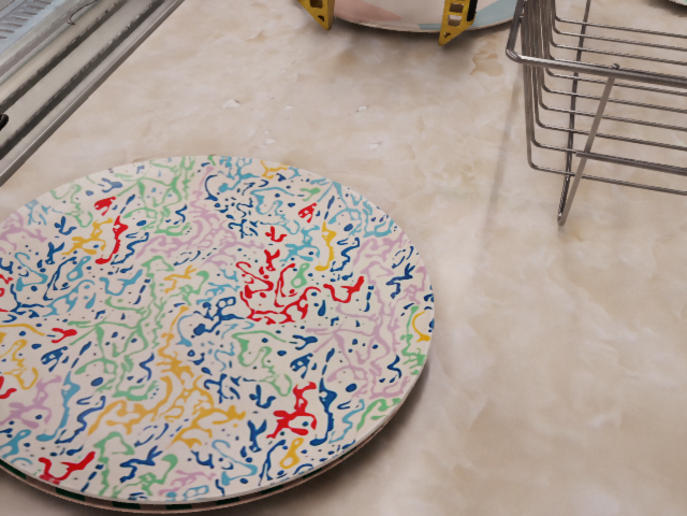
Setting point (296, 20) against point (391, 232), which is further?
point (296, 20)

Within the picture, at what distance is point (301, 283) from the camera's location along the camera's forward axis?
0.464 metres

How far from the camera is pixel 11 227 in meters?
0.477

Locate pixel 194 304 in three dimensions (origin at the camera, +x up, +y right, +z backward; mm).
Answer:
(-25, -79, -447)

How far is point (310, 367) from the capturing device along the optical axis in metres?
0.418

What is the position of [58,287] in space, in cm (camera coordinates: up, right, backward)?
(-1.6, -15.3, -45.2)

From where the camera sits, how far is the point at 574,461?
1.299 feet

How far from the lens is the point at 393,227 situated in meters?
0.491

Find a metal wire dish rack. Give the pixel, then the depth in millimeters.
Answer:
(527, 29), 505 millimeters

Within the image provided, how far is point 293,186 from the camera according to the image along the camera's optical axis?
52.5 cm

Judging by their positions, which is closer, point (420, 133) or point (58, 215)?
point (58, 215)

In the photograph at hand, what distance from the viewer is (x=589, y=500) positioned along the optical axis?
0.380 m

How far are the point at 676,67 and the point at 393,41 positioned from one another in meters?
0.237

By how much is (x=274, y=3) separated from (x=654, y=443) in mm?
521

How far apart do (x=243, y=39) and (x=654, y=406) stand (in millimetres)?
450

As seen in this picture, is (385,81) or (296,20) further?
(296,20)

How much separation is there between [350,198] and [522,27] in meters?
0.140

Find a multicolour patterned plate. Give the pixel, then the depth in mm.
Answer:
(172, 375), 409 mm

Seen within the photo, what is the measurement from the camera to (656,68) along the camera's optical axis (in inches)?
27.56
